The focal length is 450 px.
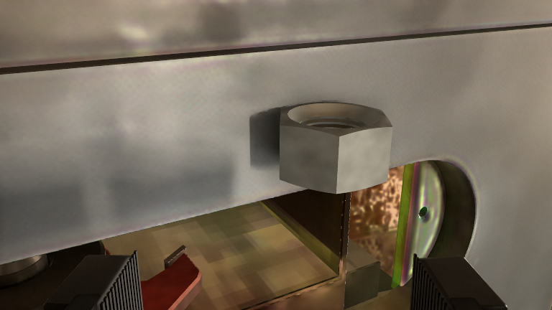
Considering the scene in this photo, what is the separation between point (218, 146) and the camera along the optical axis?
0.145 metres

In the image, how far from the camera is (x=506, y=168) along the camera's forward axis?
0.739 ft

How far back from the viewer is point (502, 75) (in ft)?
0.659

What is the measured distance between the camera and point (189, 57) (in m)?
0.131

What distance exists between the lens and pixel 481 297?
0.070 meters

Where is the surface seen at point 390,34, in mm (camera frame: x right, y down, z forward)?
(44, -46, 174)

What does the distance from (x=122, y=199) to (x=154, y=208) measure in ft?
0.034

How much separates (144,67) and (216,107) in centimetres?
2.5

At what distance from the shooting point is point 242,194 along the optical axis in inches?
6.11

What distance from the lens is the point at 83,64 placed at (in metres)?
0.121

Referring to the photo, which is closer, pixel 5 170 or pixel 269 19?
pixel 5 170

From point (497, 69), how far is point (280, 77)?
4.27 inches

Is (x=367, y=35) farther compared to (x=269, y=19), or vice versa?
(x=367, y=35)

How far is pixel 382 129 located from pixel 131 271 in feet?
0.262

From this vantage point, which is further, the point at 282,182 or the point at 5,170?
the point at 282,182

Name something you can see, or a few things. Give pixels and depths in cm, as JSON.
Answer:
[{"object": "silver hex nut", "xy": [338, 147], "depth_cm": 12.5}]

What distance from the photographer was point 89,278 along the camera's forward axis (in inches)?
2.93

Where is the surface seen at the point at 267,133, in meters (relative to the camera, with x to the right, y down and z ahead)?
(-0.003, -0.007, 0.152)
